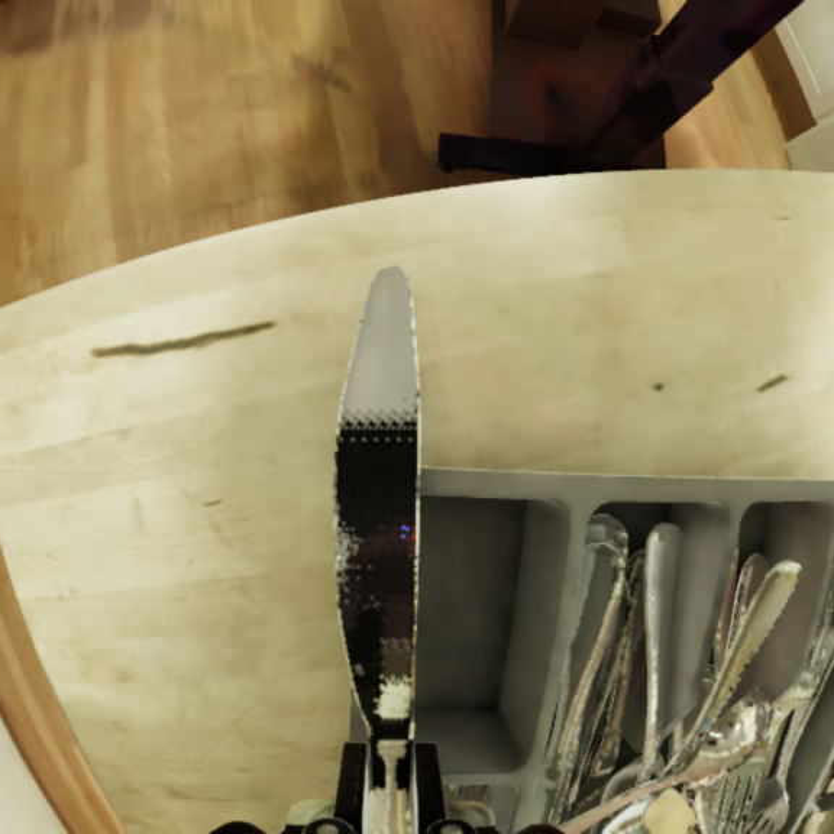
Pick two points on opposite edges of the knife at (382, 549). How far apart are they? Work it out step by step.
Actual size ≈ 2.2 cm
Edges: (334, 548), (418, 550)
Size in the image = sqrt((418 - 334)^2 + (550 - 548)^2) = 84 px
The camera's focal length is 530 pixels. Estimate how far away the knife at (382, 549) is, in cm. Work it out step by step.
Distance = focal length * actual size / size in the image = 530 * 2.2 / 84 = 13.9 cm
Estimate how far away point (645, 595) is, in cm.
18.4
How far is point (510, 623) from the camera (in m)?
0.204
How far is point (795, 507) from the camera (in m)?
0.187
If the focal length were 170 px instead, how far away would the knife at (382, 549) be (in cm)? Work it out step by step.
Distance = focal length * actual size / size in the image = 170 * 2.2 / 84 = 4.5 cm
